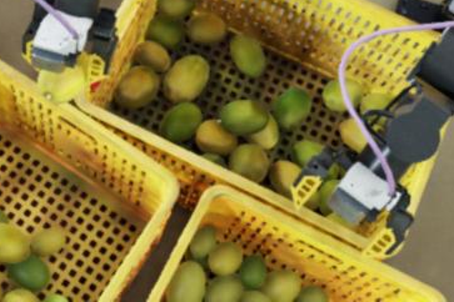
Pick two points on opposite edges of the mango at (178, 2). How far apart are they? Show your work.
Real size ≈ 7.2 cm
Endpoints: (155, 2), (197, 2)
Size in pixels = 197 − 155 = 42 px
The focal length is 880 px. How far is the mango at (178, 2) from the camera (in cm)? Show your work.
Depth = focal length × real size ÷ size in pixels = 880 × 7.2 ÷ 42 = 150.9 cm
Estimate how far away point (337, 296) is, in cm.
135.1
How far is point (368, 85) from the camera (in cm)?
150.6
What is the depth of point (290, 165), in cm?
142.4
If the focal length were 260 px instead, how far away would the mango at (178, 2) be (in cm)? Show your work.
Depth = focal length × real size ÷ size in pixels = 260 × 7.2 ÷ 42 = 44.6 cm
